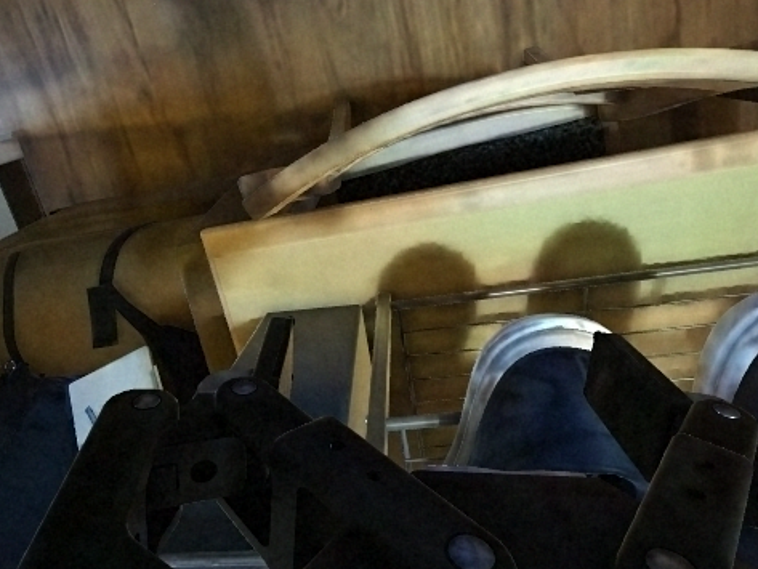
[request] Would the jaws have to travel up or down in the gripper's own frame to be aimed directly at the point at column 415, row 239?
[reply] down
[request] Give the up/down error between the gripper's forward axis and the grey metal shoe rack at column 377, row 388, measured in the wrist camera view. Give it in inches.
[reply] down: 6 in
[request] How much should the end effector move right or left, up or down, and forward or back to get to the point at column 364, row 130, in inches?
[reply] left: 0 in; up: 1 in; forward: 12 in
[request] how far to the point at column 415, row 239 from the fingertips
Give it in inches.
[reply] 17 in
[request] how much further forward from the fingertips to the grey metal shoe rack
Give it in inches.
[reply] 9 in
